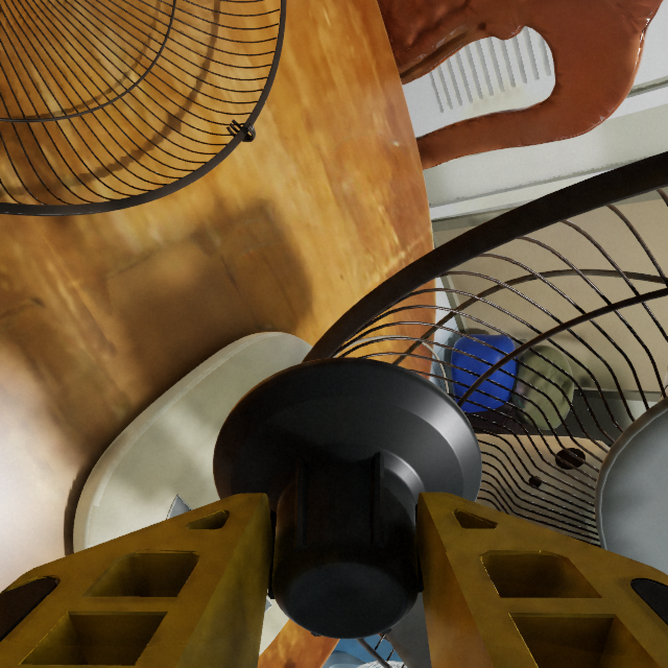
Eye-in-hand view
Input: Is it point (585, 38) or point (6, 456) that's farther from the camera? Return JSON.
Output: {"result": "point (585, 38)"}
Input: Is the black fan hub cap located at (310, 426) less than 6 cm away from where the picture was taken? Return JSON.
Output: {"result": false}
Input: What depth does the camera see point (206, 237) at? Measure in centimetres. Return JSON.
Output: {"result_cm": 44.1}
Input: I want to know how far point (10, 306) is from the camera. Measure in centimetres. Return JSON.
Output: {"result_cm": 32.9}
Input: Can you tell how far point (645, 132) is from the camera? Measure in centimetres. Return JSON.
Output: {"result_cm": 157.9}
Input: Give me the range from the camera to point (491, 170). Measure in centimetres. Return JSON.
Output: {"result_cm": 189.4}
